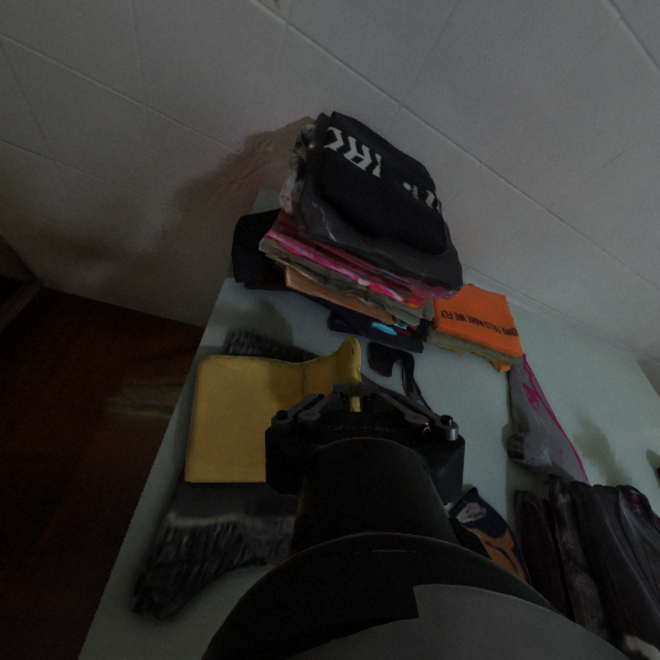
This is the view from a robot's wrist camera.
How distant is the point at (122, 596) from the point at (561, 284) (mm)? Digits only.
1061
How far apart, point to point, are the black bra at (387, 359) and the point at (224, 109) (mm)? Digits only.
523
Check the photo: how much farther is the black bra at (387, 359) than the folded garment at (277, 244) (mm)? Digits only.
125
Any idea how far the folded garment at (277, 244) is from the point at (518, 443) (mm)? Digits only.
564
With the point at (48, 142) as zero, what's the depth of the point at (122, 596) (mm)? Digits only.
-283
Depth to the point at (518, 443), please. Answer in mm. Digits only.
475
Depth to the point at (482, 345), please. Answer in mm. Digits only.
542
